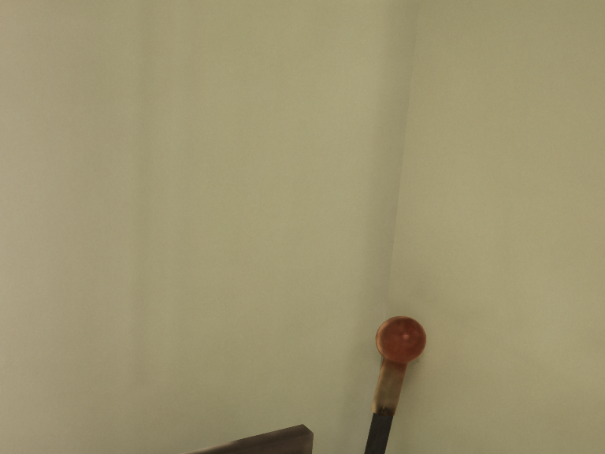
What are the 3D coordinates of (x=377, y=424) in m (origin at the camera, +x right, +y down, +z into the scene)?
(0.072, 0.188, 0.861)

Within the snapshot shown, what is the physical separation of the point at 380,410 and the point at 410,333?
82 millimetres

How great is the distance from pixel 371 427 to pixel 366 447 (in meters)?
0.02

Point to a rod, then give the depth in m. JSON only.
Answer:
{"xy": [392, 338], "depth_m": 0.837}

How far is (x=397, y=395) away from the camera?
33.75 inches

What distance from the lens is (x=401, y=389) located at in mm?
862

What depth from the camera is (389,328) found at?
84.3cm

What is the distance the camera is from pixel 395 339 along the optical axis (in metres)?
0.84

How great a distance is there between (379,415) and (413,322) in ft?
0.32

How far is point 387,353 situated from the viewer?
0.84 meters

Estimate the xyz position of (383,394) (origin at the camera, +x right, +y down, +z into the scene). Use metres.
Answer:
(0.077, 0.159, 0.855)

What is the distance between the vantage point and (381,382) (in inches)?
33.71

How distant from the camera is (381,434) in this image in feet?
2.83

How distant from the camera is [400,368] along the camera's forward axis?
851 millimetres

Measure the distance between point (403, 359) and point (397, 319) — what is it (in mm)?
38
